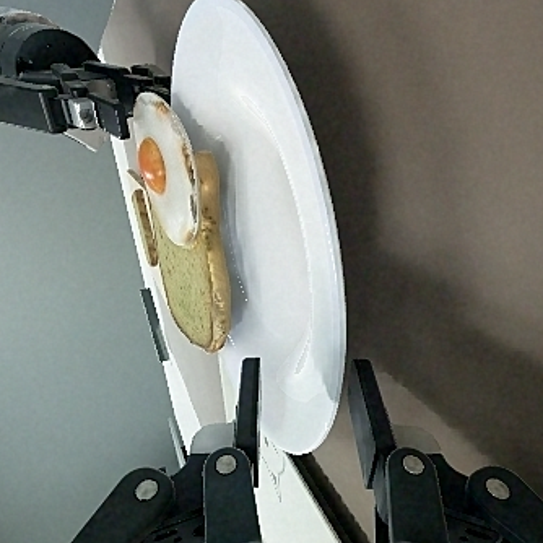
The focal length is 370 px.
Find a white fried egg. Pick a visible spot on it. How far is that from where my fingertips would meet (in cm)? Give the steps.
Where the fingertips would meet: pixel (305, 376), depth ≈ 13.8 cm
White fried egg: pixel (150, 125), depth ≈ 24.4 cm
Forward = object depth - fingertip depth = 24.4 - 13.8 = 10.6 cm
Right of the fingertips ≈ -9.2 cm
Down from the fingertips ≈ -14.1 cm
Straight-line distance = sqrt(forward^2 + right^2 + down^2) = sqrt(10.6^2 + (-9.2)^2 + (-14.1)^2) = 19.9 cm
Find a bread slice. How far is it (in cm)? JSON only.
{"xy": [205, 319], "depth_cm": 26.8}
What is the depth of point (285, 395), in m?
0.194
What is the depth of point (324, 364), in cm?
13.4
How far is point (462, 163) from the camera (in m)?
0.096
